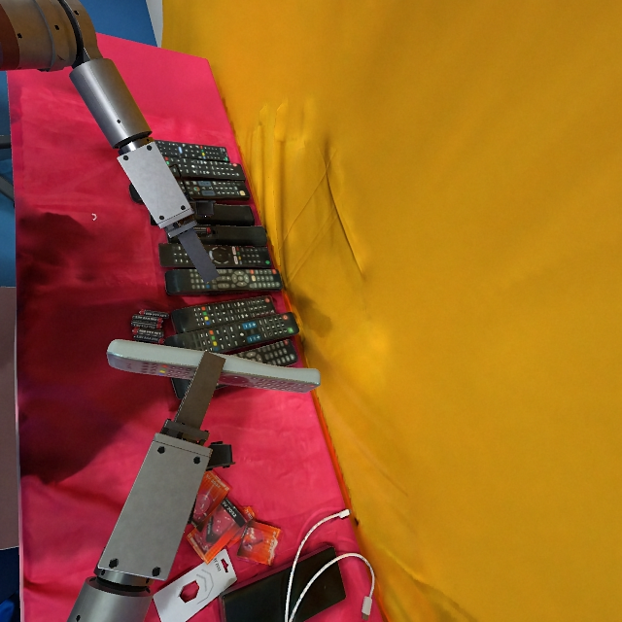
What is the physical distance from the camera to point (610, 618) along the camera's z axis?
28.3 centimetres

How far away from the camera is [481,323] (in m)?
0.351

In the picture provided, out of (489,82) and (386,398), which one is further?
(386,398)

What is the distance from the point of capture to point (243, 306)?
2.008 ft

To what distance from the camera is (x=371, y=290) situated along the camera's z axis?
486mm

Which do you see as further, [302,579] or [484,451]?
[302,579]

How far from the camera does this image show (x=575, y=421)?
0.289 meters

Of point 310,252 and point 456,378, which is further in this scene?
point 310,252

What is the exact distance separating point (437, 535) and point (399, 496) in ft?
0.219

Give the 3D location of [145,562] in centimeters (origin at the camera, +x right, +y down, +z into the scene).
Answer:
(-10.6, 16.1, 22.3)

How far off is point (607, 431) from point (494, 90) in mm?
300

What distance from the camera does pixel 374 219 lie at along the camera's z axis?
1.508 ft

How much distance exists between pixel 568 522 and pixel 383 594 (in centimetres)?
37.0

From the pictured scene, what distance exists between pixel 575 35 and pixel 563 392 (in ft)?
0.905

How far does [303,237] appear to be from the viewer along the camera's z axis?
0.621 metres

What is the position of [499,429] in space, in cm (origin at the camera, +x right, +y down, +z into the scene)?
(18.8, 11.8, 34.8)

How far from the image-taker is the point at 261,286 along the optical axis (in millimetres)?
649
